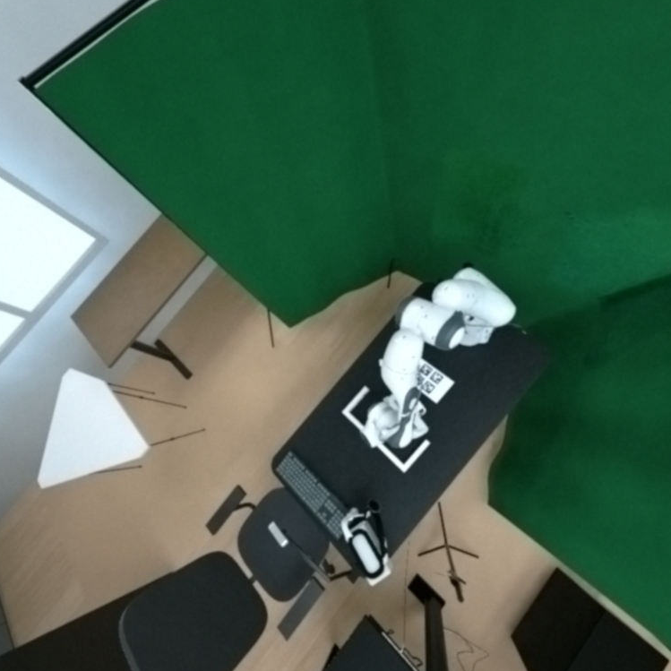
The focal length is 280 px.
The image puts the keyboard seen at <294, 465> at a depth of 51.4 inches.
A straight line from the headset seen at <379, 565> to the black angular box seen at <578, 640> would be 36.2 inches long.
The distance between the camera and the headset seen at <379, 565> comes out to 39.0 inches.
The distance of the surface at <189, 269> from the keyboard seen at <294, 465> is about 64.0 inches.
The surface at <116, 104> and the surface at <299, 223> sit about 34.2 inches from each other.
